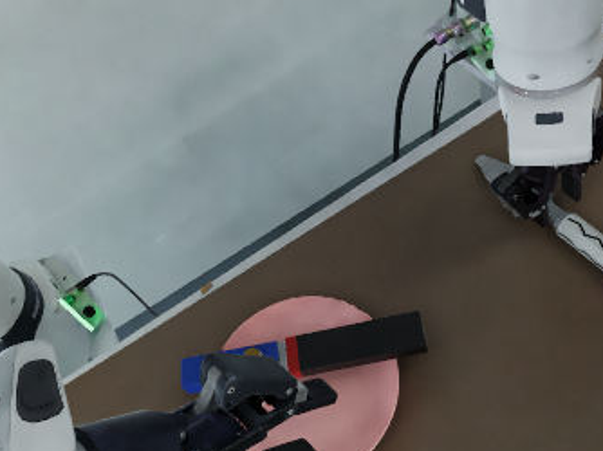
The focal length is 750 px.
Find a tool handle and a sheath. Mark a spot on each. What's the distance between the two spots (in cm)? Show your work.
Tool handle: at (600, 244), depth ≈ 74.7 cm
Sheath: at (383, 336), depth ≈ 73.5 cm
Difference across the image ≈ 23.5 cm
Depth difference = 74.7 - 73.5 = 1.2 cm
Distance = √(difference across the image² + depth difference²) = √(23.5² + 1.2²) = 23.5 cm
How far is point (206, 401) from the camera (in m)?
0.435
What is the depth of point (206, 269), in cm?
182.3
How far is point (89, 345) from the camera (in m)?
0.998
